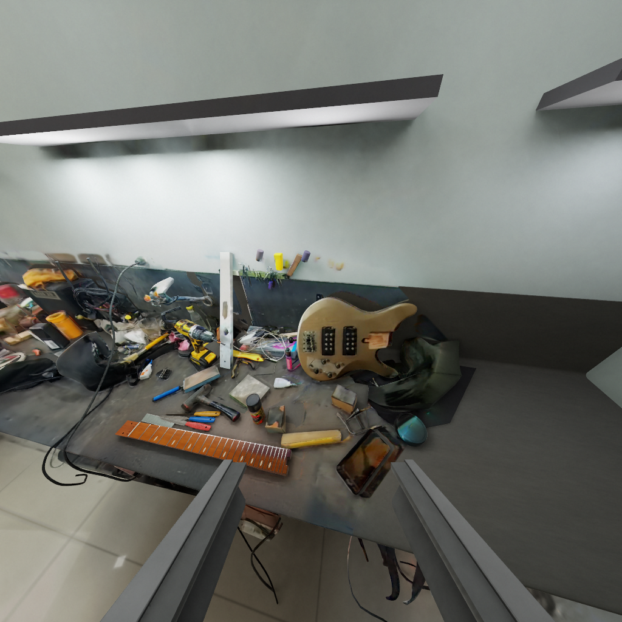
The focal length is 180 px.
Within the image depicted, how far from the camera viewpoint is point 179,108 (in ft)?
1.279

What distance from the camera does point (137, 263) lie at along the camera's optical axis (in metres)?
0.797

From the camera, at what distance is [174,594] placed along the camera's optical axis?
49 mm

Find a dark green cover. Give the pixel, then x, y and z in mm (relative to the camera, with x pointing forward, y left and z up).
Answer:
(423, 369), at (691, -419, -219)

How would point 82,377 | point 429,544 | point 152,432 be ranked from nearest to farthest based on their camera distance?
point 429,544 → point 152,432 → point 82,377

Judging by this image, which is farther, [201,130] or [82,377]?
[82,377]

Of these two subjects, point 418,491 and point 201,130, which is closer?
point 418,491

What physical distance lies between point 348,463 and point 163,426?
0.602 meters

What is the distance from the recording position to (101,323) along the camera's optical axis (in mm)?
985

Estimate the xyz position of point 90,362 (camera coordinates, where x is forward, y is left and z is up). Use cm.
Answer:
(68.4, 81.6, -19.2)

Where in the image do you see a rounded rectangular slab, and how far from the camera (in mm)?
[367, 451], 536 mm

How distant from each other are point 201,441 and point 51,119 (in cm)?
91.1

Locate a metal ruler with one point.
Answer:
(227, 358)

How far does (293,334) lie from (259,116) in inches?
27.90

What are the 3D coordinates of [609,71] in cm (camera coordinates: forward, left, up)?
(28.1, -45.5, 36.4)

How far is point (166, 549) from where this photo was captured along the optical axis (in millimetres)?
58

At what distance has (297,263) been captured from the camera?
26.98 inches

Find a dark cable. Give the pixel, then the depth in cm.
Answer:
(65, 455), 56.8 cm

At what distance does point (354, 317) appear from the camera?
0.677 m

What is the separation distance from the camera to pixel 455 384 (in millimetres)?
708

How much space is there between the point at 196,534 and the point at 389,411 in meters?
0.687
